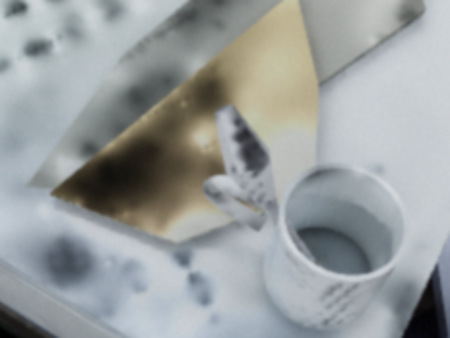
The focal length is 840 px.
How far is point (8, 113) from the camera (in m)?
0.546
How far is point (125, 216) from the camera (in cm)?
50.9
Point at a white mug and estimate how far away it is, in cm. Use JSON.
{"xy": [367, 206], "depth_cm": 47.8}
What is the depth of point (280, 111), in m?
0.540
